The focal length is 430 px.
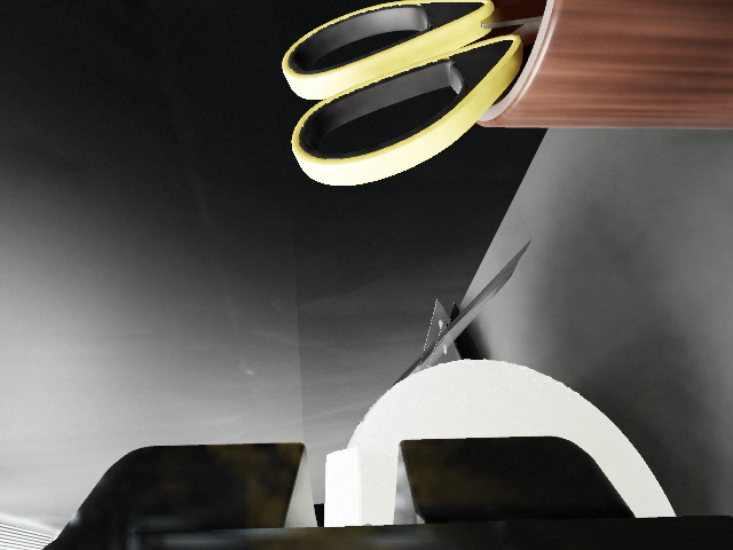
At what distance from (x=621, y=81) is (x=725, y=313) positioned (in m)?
0.118

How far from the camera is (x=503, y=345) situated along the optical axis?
0.377 m

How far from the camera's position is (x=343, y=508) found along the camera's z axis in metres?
0.188

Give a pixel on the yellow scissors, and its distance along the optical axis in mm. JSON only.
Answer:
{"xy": [487, 60], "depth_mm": 138}

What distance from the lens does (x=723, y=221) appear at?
17.9 centimetres

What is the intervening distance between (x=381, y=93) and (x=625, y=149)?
0.155 metres

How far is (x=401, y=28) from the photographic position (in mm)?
177

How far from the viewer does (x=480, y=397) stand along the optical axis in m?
0.195

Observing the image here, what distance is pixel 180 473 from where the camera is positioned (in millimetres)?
41

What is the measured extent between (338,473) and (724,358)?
0.176 metres

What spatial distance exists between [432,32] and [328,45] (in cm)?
5.0

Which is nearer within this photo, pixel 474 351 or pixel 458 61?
pixel 458 61

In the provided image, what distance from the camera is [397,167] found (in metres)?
0.133

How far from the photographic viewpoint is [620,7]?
0.111m

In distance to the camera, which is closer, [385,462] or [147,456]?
[147,456]

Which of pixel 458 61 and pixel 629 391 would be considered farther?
pixel 629 391

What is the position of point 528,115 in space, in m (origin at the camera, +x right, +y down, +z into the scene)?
(0.052, -0.051, 0.137)

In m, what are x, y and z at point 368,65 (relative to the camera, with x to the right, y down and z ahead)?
(0.001, -0.077, 0.158)
